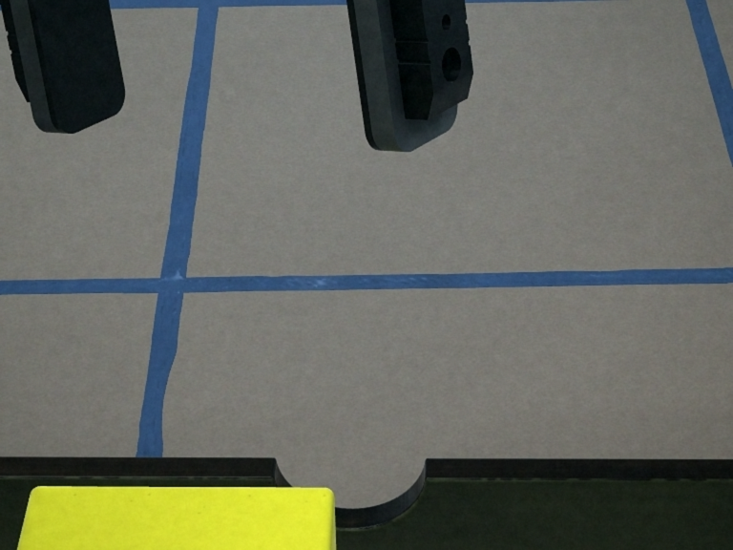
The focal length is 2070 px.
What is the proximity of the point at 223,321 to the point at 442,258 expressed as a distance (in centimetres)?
9.5

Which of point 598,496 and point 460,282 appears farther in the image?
point 460,282

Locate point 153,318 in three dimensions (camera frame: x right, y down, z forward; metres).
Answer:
(-0.083, 0.017, 0.808)

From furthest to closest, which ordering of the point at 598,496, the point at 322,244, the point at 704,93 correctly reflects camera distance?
the point at 704,93
the point at 322,244
the point at 598,496

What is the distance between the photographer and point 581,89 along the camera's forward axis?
94.6cm

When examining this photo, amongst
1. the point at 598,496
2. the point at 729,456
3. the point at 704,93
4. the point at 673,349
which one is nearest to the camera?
the point at 598,496

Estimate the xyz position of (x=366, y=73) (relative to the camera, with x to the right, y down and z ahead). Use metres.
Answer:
(0.000, -0.037, 0.378)

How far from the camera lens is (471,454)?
29.07 inches

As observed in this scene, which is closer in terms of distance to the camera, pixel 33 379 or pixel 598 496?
pixel 598 496

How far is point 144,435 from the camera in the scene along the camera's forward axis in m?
0.749

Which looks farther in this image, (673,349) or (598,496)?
(673,349)

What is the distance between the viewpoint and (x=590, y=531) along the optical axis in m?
0.573

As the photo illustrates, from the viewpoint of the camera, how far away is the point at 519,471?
566mm

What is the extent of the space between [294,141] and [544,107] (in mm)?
115

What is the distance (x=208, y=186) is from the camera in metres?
0.884

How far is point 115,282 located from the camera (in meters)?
0.828

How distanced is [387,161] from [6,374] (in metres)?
0.206

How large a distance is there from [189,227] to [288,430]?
0.139 metres

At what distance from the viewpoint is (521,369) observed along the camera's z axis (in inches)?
30.63

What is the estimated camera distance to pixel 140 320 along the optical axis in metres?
0.807

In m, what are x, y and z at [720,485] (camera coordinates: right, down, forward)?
(0.096, 0.057, 0.563)

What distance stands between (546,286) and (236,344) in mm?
126

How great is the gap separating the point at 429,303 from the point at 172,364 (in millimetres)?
105
